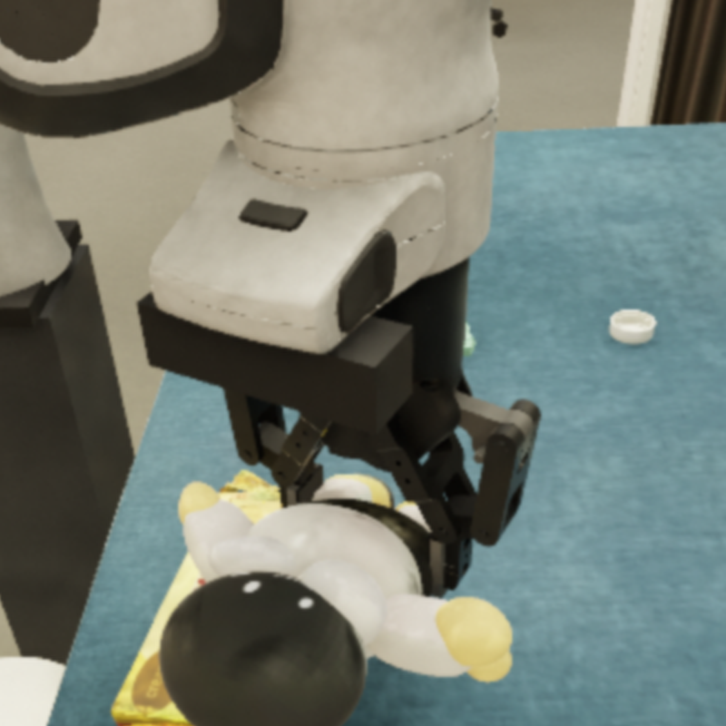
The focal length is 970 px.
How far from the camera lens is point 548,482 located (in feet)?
2.048

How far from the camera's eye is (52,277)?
854 millimetres

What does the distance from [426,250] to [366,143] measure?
4.0 cm

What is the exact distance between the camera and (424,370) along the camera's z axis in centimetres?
35.9

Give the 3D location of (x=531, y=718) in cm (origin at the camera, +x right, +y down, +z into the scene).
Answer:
(8.3, 17.5, 47.1)

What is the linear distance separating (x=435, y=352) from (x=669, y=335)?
17.99 inches

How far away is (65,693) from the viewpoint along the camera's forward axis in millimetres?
486

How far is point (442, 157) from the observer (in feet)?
1.016

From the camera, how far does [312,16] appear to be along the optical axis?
11.11 inches

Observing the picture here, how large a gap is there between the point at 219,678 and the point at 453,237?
175mm

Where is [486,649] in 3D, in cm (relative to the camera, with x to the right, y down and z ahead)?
(4.7, 10.8, 36.1)

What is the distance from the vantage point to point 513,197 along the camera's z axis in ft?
3.243

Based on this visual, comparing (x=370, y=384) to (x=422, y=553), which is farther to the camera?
(x=422, y=553)

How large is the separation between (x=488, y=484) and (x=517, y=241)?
557 millimetres

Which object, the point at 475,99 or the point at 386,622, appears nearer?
the point at 475,99

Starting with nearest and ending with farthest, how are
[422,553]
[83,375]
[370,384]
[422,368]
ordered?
1. [370,384]
2. [422,368]
3. [422,553]
4. [83,375]

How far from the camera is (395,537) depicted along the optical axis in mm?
411

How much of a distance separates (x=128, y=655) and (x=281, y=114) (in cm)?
32.6

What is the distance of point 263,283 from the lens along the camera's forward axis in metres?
0.286

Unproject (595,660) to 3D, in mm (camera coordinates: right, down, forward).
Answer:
(121, 154, 502)

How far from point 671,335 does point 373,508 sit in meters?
0.418

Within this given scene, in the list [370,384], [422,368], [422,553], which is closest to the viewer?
[370,384]
